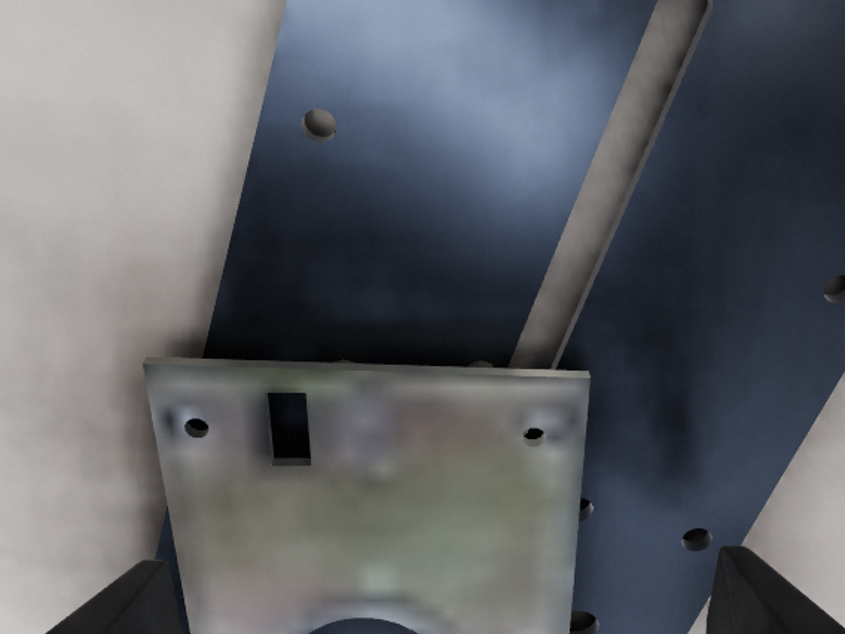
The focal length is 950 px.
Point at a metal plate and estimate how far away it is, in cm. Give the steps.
Pixel: (444, 485)
Opposite edges: (175, 546), (575, 550)
Apparent span = √((575 − 175)² + (550 − 546)²) = 400 px
True span ≈ 4.9 cm
Distance from the camera = focal length × true span / apparent span = 950 × 4.9 / 400 = 11.6 cm
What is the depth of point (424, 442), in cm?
11.1
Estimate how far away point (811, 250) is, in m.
0.107
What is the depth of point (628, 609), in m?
0.132
